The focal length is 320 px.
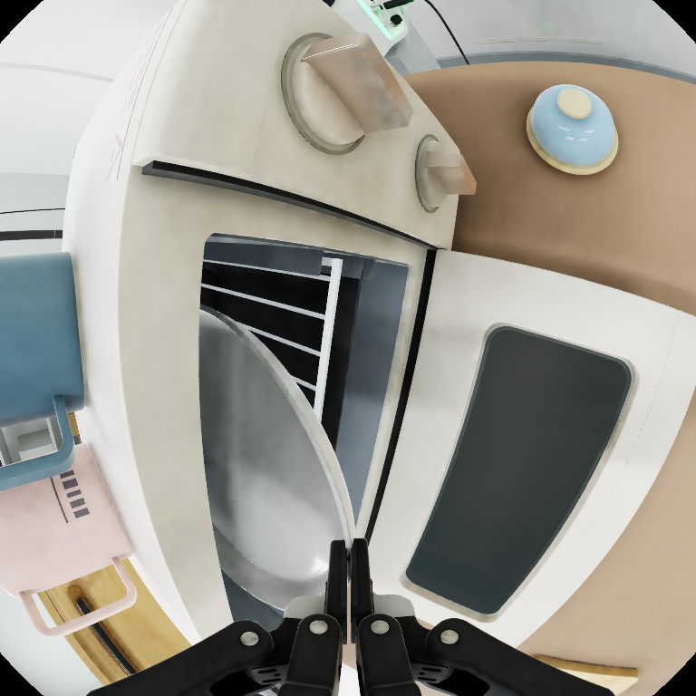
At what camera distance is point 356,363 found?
0.204 m

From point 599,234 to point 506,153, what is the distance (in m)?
0.083

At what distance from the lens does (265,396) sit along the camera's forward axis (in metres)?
0.135

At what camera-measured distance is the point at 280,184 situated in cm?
6.9

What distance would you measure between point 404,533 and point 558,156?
278mm

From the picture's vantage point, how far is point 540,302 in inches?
5.49

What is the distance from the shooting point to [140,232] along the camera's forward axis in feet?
0.181

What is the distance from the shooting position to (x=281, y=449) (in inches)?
5.29

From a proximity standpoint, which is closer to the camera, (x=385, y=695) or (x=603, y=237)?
(x=385, y=695)

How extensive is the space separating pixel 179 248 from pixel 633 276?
231 mm

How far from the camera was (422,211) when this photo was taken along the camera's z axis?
0.135 m

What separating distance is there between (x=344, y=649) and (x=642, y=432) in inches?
20.63

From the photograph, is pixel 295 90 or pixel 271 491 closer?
pixel 295 90

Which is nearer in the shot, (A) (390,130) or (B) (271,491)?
(A) (390,130)

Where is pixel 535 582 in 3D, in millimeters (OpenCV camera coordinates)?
(128, 160, 149)

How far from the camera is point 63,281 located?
3.61 inches

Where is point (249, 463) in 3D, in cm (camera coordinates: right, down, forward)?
(-5.1, 5.9, 15.1)
